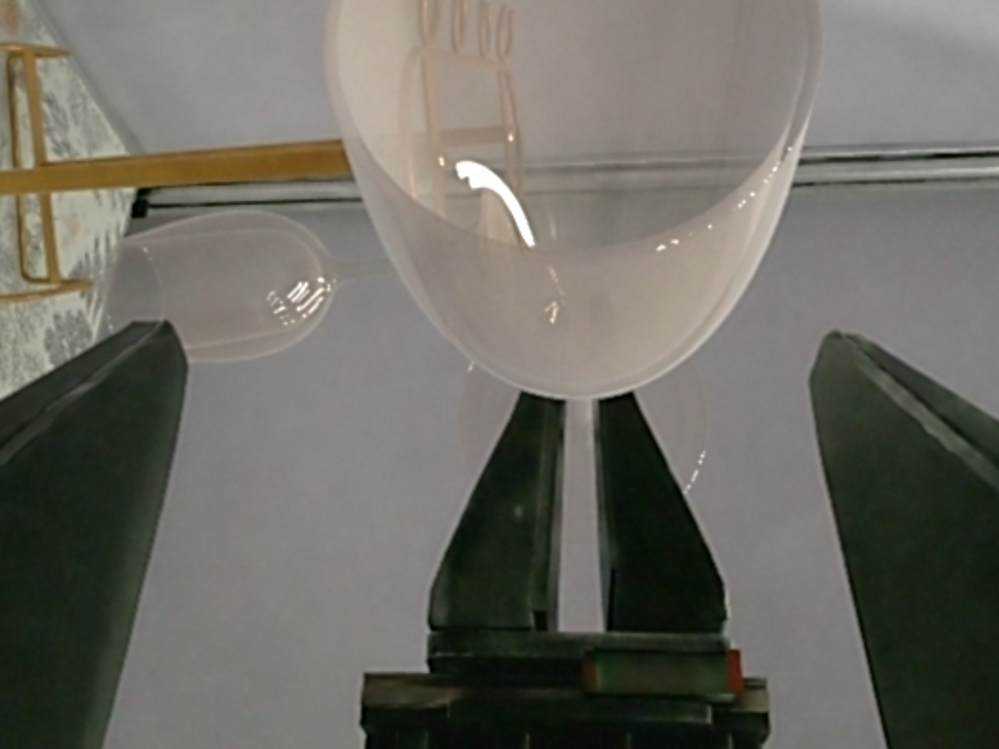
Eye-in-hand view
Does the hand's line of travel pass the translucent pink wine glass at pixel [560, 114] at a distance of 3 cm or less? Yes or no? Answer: Yes.
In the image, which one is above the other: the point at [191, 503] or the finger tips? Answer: The finger tips.
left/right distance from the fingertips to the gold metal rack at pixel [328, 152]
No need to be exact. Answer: Left by 7 cm.
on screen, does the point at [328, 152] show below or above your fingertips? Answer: Above.
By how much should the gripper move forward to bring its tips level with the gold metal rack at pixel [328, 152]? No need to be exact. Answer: 21 cm.
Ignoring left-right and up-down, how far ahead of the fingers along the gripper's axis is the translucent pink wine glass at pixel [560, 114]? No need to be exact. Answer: 5 cm.
